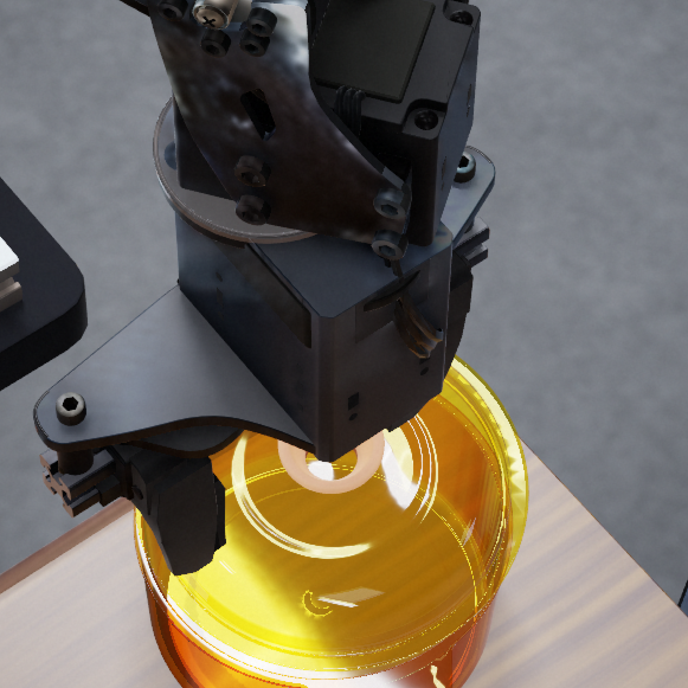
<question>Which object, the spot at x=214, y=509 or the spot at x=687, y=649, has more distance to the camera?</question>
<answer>The spot at x=687, y=649.</answer>
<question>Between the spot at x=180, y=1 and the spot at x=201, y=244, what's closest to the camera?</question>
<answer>The spot at x=180, y=1.</answer>
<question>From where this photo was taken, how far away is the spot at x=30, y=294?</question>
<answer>81 centimetres.</answer>
